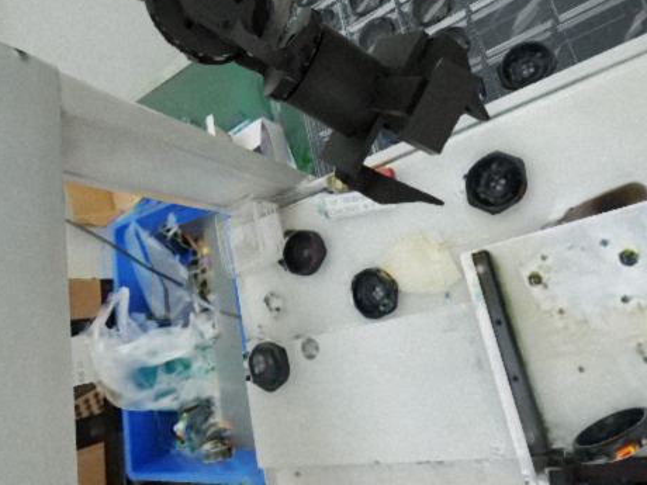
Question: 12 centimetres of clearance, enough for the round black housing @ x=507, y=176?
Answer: yep

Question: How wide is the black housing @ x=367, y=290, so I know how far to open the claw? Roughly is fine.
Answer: 5 centimetres

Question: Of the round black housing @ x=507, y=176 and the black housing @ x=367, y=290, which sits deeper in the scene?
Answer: the black housing

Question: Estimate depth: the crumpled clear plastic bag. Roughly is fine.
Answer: 65 centimetres

